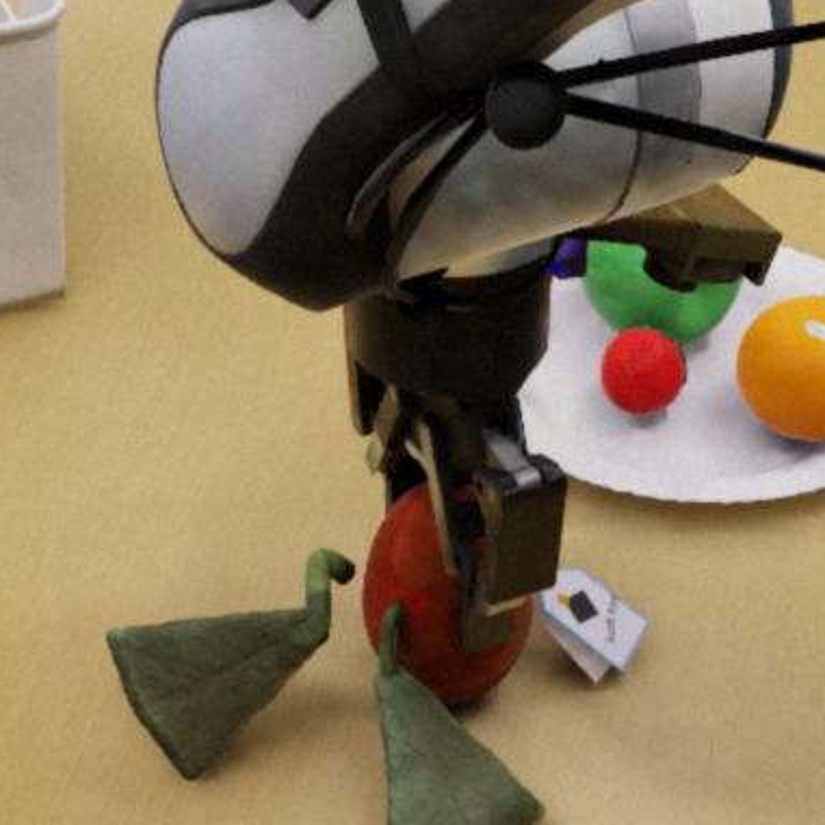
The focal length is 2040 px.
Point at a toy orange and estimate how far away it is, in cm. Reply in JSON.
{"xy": [791, 384], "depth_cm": 93.2}
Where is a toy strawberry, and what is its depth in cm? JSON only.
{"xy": [639, 380], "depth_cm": 95.7}
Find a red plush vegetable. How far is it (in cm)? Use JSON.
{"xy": [434, 808], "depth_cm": 77.6}
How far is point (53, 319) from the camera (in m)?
1.050
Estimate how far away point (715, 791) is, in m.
0.810
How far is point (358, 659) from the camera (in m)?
0.865
